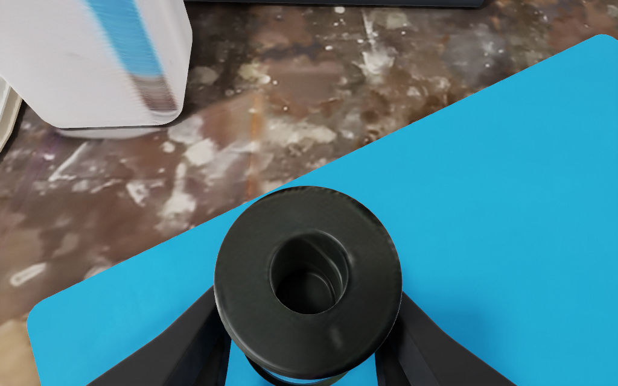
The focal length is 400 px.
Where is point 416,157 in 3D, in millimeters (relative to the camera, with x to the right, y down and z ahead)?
(52, -17, 192)

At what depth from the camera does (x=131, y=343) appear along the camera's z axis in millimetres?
152

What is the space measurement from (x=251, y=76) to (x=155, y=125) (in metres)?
0.056

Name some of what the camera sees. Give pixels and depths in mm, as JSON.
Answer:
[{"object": "black cylindrical crimp holder", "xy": [315, 321], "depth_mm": 76}]

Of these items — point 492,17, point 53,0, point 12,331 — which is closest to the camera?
point 53,0

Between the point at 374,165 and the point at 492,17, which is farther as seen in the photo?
the point at 492,17

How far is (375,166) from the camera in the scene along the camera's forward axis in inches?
7.45

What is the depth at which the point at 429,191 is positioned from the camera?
18.4cm

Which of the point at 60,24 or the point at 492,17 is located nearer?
the point at 60,24

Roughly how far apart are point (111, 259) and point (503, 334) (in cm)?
16.3

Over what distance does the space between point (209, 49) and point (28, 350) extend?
16.5 cm

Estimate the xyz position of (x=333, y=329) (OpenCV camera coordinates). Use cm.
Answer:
(0.5, 2.6, 7.6)

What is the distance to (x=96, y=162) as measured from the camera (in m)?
0.189

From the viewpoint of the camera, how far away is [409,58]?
224 millimetres

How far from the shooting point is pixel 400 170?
0.619 feet

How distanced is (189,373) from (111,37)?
0.126 m

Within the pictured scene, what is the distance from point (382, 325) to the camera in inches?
3.00

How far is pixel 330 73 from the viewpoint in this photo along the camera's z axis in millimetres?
218
